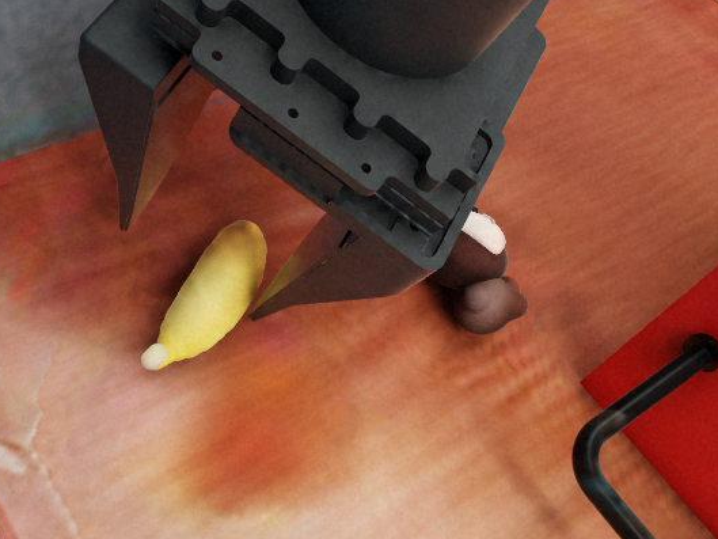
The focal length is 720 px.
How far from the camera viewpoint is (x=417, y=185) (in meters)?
0.17

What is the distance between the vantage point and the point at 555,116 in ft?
1.23

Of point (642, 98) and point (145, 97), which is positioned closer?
point (145, 97)

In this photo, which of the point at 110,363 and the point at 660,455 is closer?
the point at 110,363

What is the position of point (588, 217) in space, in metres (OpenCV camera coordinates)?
(0.101, -0.021, 0.336)

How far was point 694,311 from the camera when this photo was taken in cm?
23.1

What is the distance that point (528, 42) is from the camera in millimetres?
229

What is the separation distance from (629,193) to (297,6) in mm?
236

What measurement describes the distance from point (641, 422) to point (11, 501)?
0.692ft

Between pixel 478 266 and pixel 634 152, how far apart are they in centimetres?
15.8

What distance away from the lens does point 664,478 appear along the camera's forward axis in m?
0.26

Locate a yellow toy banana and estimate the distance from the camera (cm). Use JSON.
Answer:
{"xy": [198, 298], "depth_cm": 22.8}

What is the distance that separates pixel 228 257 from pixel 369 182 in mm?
91

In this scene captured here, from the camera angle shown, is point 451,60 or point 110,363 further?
point 110,363

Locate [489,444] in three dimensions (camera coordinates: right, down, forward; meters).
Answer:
(0.045, 0.062, 0.251)

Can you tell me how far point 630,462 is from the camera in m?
0.26

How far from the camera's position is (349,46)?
164mm

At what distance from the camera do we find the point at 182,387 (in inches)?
9.07
